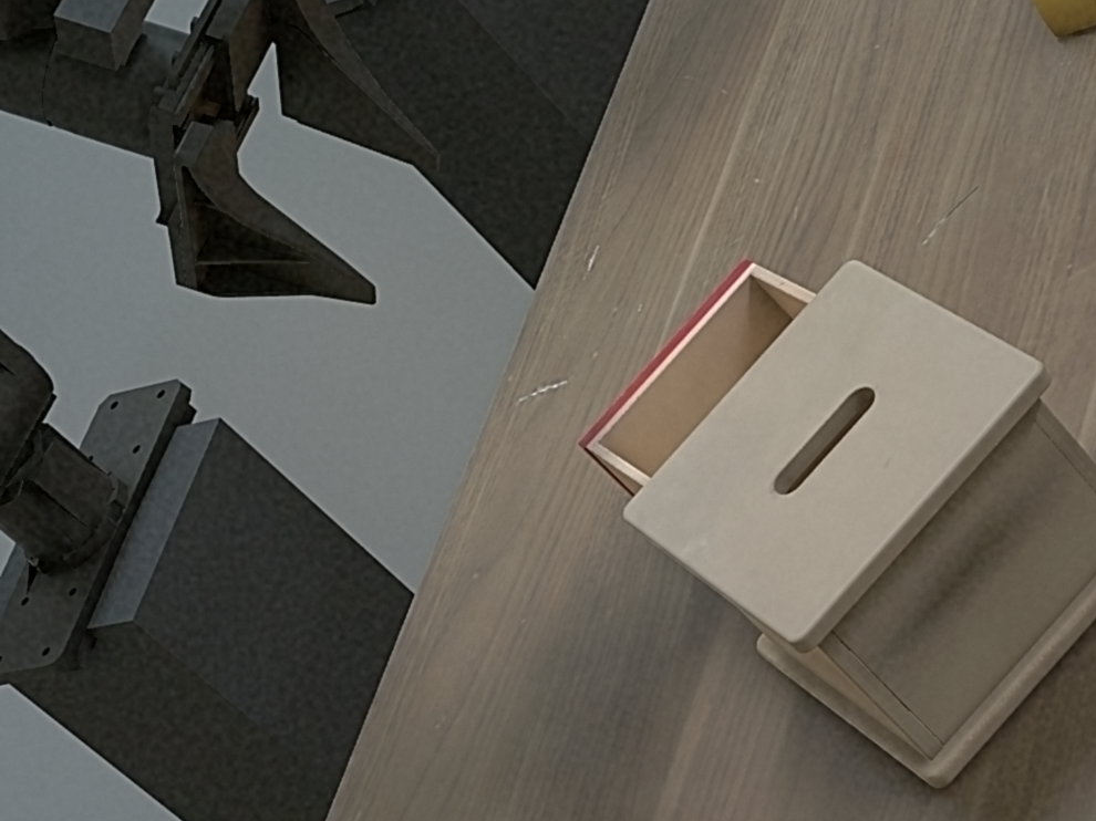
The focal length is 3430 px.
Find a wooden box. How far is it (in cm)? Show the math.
Location: (938, 645)
Edge pixels: (748, 370), (1063, 654)
Span in pixels = √((1063 − 748)² + (654 − 370)²) = 424 px
True span ≈ 18.3 cm
Distance from the camera = focal length × true span ÷ span in pixels = 3430 × 18.3 ÷ 424 = 148.0 cm
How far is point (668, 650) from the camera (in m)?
1.576
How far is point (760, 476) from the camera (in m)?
1.422
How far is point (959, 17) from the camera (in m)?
1.736
